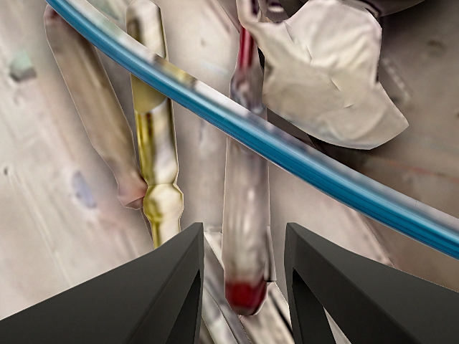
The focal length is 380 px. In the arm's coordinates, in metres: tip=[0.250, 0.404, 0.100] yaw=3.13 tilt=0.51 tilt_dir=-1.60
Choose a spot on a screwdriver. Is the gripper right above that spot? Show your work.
Screwdriver: at (72, 51)
Going straight down, the gripper lands at: (243, 238)
Gap right in the image ≈ -0.060 m
Gap up in the image ≈ 0.066 m
Image right, in the arm's axes = (cos(yaw), sin(yaw)) = (cos(3.13), sin(3.13)) = (-1.000, 0.012)
Image up, in the arm's axes = (-sin(yaw), cos(yaw)) = (-0.012, -1.000)
Move = gap right · image right + gap up · image up = -0.060 · (-1.000, 0.012) + 0.066 · (-0.012, -1.000) = (0.059, -0.067) m
Target = tip + move = (0.250, 0.404) + (0.059, -0.067) = (0.309, 0.337) m
Distance to move = √(0.059² + (-0.067)²) = 0.089 m
Lined up (within 0.02 m)? 0.089 ≥ 0.02, so no
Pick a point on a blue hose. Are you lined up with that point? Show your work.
Blue hose: at (144, 60)
Going straight down, the gripper lands at: (243, 238)
Gap right in the image ≈ -0.032 m
Gap up in the image ≈ 0.059 m
Image right, in the arm's axes = (cos(yaw), sin(yaw)) = (cos(3.13), sin(3.13)) = (-1.000, 0.012)
Image up, in the arm's axes = (-sin(yaw), cos(yaw)) = (-0.012, -1.000)
Move = gap right · image right + gap up · image up = -0.032 · (-1.000, 0.012) + 0.059 · (-0.012, -1.000) = (0.031, -0.059) m
Target = tip + move = (0.250, 0.404) + (0.031, -0.059) = (0.281, 0.345) m
Distance to move = √(0.031² + (-0.059)²) = 0.067 m
Lined up (within 0.02 m)? 0.067 ≥ 0.02, so no
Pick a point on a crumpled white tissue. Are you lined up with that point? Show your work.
Crumpled white tissue: at (329, 72)
Going straight down, the gripper lands at: (243, 238)
Gap right in the image ≈ 0.028 m
Gap up in the image ≈ 0.054 m
Image right, in the arm's axes = (cos(yaw), sin(yaw)) = (cos(3.13), sin(3.13)) = (-1.000, 0.012)
Image up, in the arm's axes = (-sin(yaw), cos(yaw)) = (-0.012, -1.000)
Move = gap right · image right + gap up · image up = 0.028 · (-1.000, 0.012) + 0.054 · (-0.012, -1.000) = (-0.029, -0.054) m
Target = tip + move = (0.250, 0.404) + (-0.029, -0.054) = (0.221, 0.350) m
Distance to move = √((-0.029)² + (-0.054)²) = 0.061 m
Lined up (within 0.02 m)? 0.061 ≥ 0.02, so no
